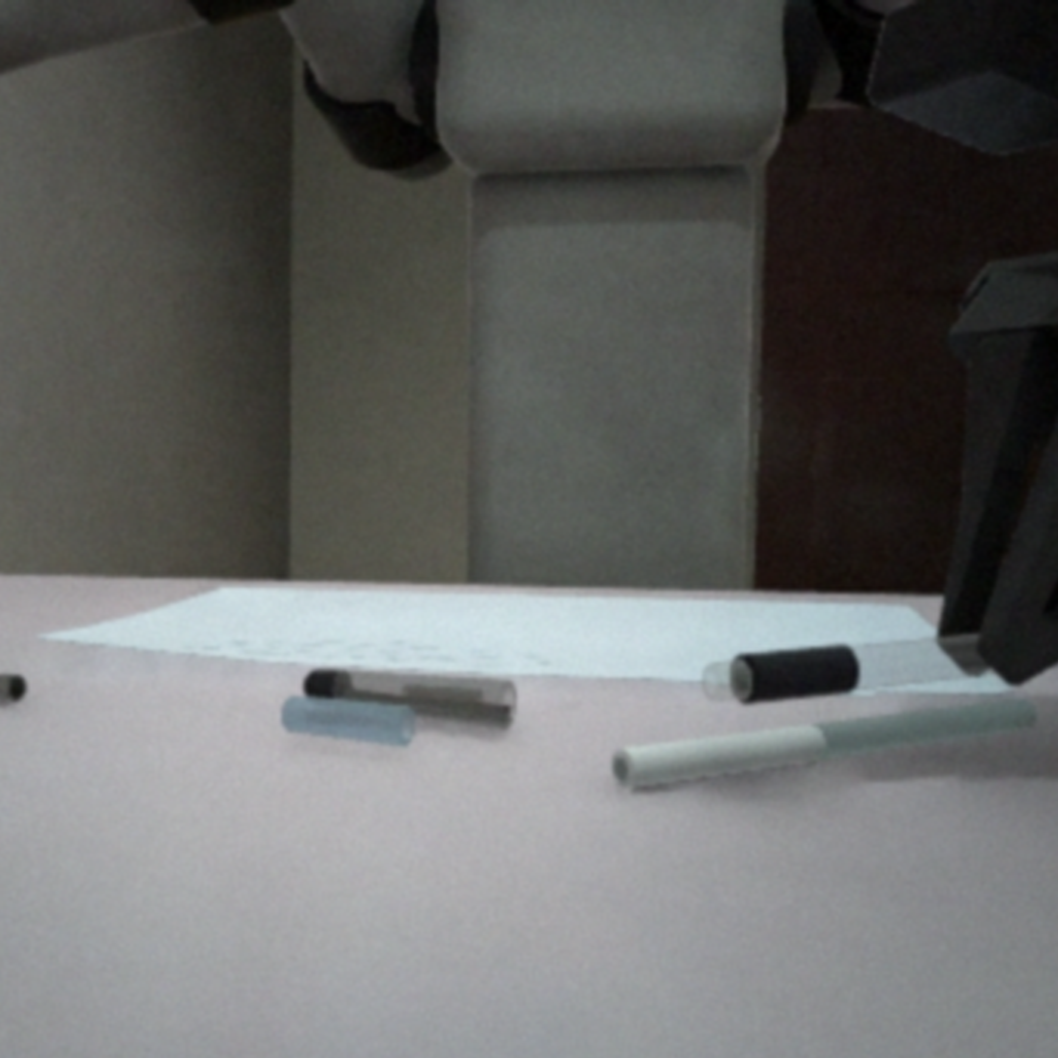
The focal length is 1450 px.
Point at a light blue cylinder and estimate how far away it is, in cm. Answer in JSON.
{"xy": [317, 719], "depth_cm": 36.0}
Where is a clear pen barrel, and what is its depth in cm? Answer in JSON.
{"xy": [914, 666], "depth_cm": 32.2}
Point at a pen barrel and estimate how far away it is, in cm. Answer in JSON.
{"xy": [864, 740], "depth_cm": 34.7}
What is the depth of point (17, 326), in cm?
205.7
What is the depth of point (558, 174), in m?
0.85
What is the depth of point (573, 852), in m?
0.27
